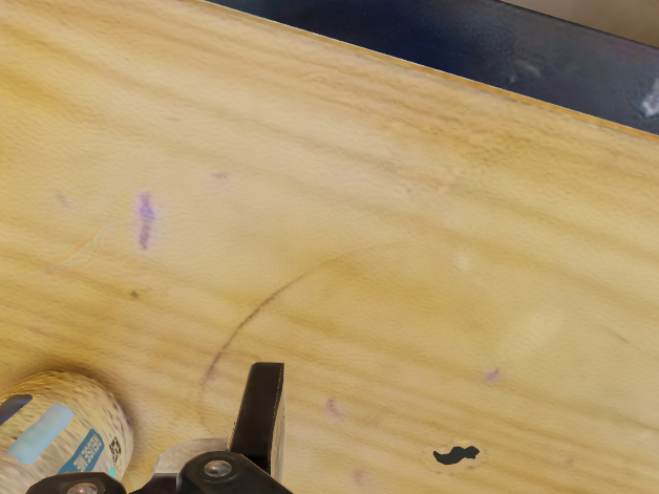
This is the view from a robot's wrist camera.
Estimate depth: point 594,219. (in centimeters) 32.1 centimetres
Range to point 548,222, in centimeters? 32.3 centimetres
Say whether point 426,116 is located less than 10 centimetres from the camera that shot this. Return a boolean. false
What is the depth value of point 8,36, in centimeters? 32.1 centimetres
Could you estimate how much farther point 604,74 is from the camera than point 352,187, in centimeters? 48.6 centimetres
